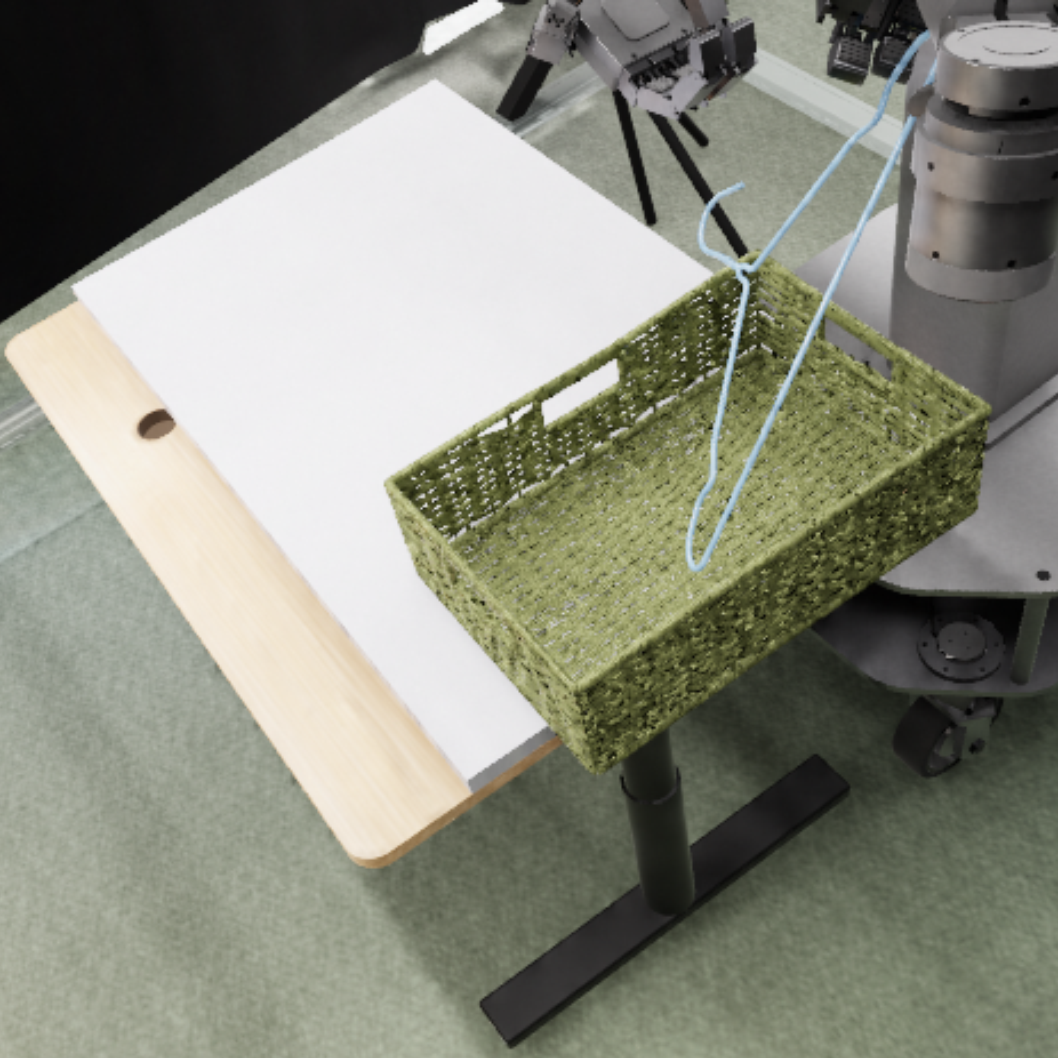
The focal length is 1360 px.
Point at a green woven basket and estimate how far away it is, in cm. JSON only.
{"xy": [666, 647], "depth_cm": 94.5}
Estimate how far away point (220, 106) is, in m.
2.619
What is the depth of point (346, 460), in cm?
126.2
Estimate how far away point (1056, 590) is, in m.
1.276
